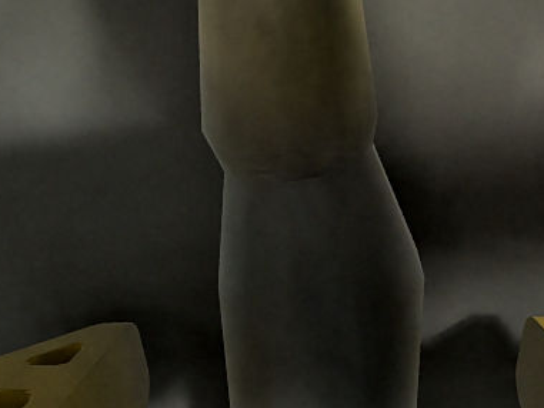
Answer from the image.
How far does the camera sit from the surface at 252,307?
Approximately 73 millimeters.

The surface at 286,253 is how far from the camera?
The surface at 286,253 sits about 70 millimeters away.

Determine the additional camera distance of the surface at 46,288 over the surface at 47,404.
31 millimeters.

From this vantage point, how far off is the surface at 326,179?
Close to 69 millimeters.

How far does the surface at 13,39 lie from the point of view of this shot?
Looks like 82 millimeters.

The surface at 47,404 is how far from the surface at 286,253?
I'd say 30 millimeters.

